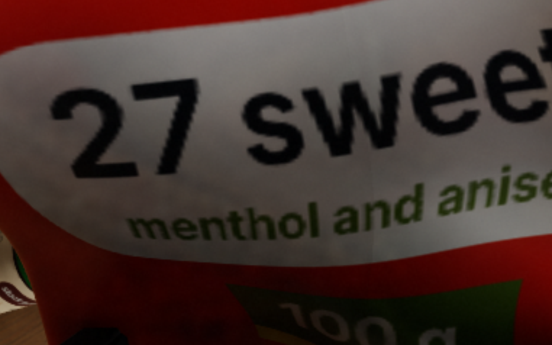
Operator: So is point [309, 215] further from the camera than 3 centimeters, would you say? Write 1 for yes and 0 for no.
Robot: 1
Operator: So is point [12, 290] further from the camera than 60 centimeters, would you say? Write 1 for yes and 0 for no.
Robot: 0
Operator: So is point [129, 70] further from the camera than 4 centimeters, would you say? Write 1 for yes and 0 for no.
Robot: 1
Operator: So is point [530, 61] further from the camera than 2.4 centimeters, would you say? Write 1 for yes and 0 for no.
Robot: 1
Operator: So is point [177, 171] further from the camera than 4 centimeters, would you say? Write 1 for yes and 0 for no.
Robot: 1
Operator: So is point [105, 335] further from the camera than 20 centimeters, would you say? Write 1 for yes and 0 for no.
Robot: 0
